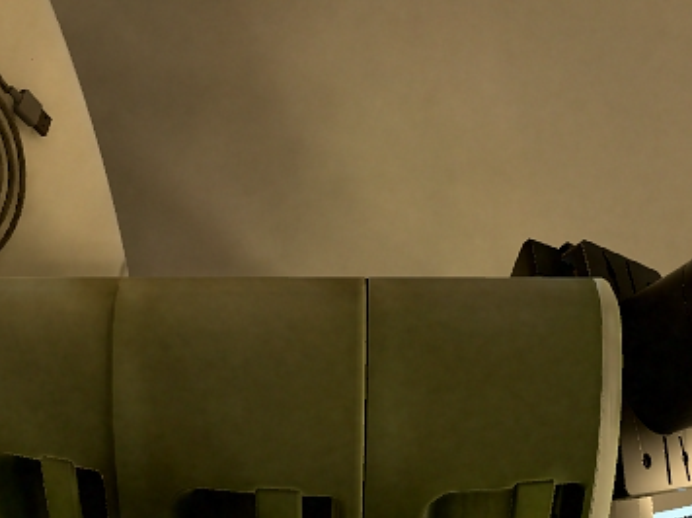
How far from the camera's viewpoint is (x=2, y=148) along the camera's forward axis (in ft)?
0.690

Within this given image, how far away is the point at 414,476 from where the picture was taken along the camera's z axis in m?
0.102

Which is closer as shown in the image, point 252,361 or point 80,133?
point 252,361

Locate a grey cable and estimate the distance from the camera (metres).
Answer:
(20, 106), 0.213 metres

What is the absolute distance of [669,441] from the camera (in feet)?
0.493

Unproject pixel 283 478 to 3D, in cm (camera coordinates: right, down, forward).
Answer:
(-1.3, 4.9, 10.1)

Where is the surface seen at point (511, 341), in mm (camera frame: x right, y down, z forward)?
(38, 18, 106)

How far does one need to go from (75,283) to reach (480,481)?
0.112 metres

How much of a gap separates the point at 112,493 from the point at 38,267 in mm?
196

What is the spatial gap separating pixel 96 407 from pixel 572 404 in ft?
0.376

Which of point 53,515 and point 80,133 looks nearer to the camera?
point 53,515

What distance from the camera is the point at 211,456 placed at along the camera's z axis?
101 mm

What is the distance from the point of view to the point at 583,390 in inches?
4.08

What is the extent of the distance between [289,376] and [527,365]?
5.4 centimetres

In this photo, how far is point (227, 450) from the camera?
10.2 centimetres

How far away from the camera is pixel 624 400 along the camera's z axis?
14.9 centimetres

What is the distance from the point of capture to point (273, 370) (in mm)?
104
